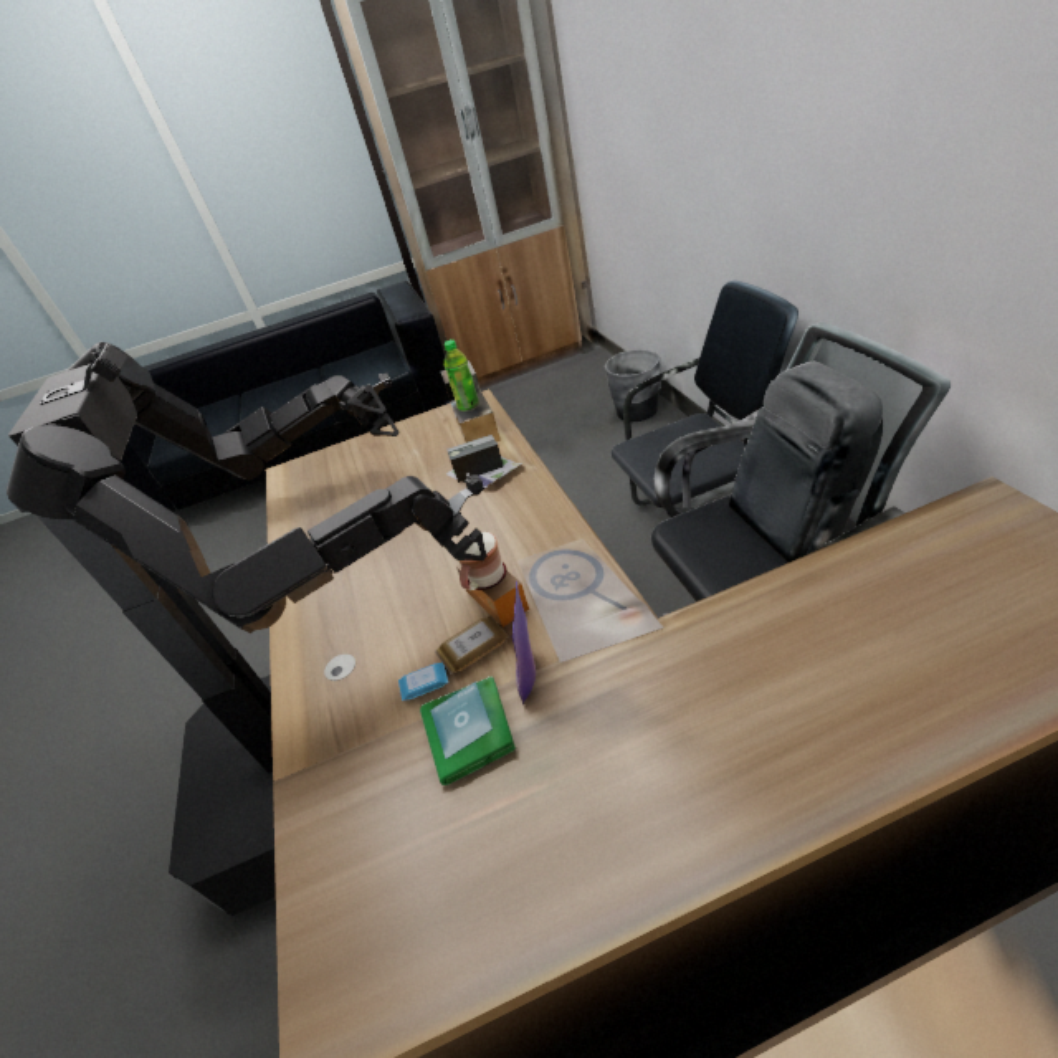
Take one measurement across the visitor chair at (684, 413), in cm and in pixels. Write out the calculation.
Physical span ≈ 76.0 cm
Edges: (628, 477), (786, 299)
Span in pixels = √((786 - 628)² + (477 - 299)²) = 238 px
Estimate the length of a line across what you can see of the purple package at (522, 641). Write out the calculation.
Physical span ≈ 18.2 cm
Edges: (519, 596), (527, 696)
Span in pixels = √((527 - 519)² + (696 - 596)²) = 100 px
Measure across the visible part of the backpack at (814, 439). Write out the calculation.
Physical span ≈ 47.6 cm
Edges: (771, 547), (841, 373)
Span in pixels = √((841 - 771)² + (547 - 373)²) = 188 px
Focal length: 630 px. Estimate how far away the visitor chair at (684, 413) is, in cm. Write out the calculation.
Distance from the camera = focal length × physical span / span in pixels = 630 × 76.0 / 238 = 201.2 cm
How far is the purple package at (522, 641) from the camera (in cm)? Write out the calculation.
Distance from the camera = focal length × physical span / span in pixels = 630 × 18.2 / 100 = 114.7 cm
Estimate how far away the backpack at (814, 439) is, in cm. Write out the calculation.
Distance from the camera = focal length × physical span / span in pixels = 630 × 47.6 / 188 = 159.5 cm
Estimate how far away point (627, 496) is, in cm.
276.5
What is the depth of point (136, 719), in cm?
235.5
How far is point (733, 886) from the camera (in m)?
0.845
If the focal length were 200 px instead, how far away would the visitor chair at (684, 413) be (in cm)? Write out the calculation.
Distance from the camera = focal length × physical span / span in pixels = 200 × 76.0 / 238 = 63.9 cm
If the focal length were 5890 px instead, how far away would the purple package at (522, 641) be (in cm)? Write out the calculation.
Distance from the camera = focal length × physical span / span in pixels = 5890 × 18.2 / 100 = 1072.0 cm
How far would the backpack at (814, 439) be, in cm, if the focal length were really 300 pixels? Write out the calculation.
Distance from the camera = focal length × physical span / span in pixels = 300 × 47.6 / 188 = 76.0 cm
